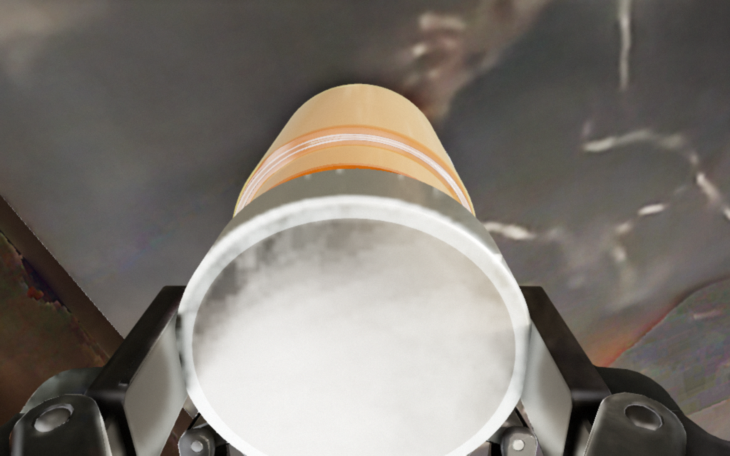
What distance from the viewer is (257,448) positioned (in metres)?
0.115

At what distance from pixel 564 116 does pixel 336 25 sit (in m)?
0.114

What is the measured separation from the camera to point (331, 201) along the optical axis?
89 millimetres

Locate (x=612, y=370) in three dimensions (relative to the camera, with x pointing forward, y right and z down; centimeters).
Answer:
(9.0, 4.7, 2.7)

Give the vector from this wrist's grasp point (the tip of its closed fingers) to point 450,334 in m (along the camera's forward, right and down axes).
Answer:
(-0.026, 0.020, 0.004)

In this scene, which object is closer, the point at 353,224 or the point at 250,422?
the point at 353,224

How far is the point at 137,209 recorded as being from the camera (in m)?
0.248

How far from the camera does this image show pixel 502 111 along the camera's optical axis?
0.741 feet

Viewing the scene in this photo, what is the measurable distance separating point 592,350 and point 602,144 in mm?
125

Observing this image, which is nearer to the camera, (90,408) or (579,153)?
(90,408)

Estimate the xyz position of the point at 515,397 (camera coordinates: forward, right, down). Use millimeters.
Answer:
(108, 34, 38)

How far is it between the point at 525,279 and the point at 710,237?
3.83 inches

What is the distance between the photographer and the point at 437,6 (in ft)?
0.680

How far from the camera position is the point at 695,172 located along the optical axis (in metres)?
0.238

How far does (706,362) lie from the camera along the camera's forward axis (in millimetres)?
287

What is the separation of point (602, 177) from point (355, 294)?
19.0cm

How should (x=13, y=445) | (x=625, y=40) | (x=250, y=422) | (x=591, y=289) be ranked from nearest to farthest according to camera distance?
(x=13, y=445) → (x=250, y=422) → (x=625, y=40) → (x=591, y=289)

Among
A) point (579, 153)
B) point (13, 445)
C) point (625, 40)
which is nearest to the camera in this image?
point (13, 445)

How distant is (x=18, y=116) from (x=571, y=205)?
0.900 ft

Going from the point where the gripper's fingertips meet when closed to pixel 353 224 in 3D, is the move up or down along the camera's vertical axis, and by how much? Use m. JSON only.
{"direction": "up", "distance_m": 0.019}

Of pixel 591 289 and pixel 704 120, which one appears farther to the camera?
pixel 591 289

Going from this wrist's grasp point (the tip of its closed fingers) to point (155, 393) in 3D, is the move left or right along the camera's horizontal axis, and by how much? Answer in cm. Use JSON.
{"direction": "left", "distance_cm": 3.8}

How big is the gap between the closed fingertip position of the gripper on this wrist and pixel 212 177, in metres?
0.142

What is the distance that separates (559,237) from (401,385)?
177 millimetres

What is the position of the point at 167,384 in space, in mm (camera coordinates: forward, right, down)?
(98, -40, 32)

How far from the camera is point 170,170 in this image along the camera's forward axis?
0.239m

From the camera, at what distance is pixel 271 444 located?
115 millimetres
